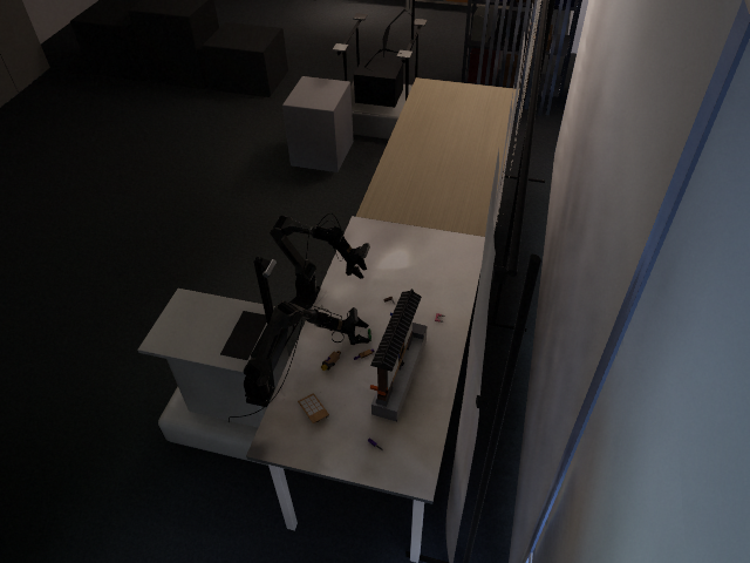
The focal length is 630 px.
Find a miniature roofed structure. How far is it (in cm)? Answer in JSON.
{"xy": [413, 334], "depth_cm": 274.6}
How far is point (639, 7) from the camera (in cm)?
186.2
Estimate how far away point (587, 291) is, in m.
1.894
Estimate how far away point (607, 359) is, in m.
1.340
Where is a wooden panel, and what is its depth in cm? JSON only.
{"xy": [313, 414], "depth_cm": 255.1}
